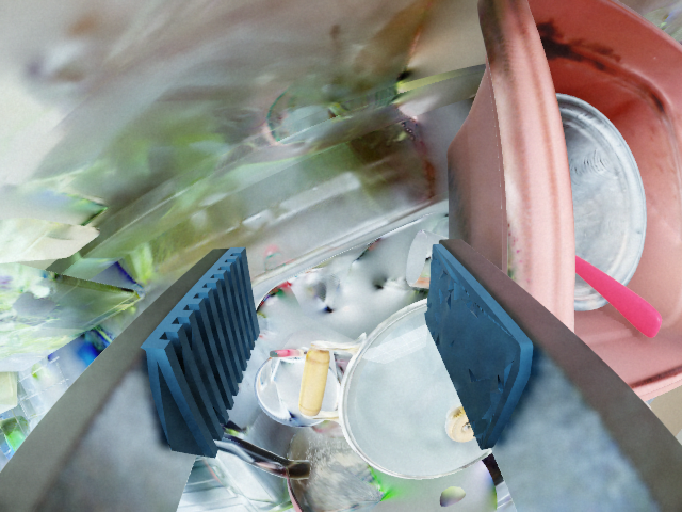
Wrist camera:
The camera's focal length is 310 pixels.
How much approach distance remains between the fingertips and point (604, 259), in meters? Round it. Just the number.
0.10
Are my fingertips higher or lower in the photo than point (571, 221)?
Lower.
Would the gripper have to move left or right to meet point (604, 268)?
right
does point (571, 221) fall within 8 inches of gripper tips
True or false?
True.
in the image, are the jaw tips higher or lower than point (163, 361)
Higher.
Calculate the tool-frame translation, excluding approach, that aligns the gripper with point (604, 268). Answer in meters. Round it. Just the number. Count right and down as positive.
[0.21, 0.04]
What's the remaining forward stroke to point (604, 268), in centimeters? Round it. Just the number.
9
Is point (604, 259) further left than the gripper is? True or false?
False.
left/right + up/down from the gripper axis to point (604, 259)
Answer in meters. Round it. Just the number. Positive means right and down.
[0.21, 0.03]
